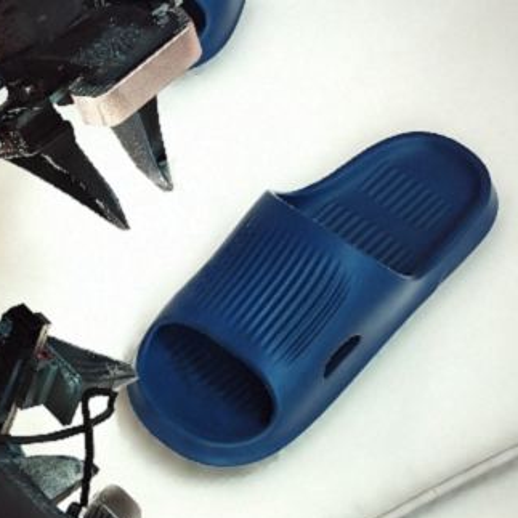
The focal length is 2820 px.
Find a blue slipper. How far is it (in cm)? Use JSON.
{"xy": [247, 387], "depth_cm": 158.5}
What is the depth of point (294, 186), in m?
1.71
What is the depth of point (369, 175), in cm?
167.9
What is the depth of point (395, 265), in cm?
163.8
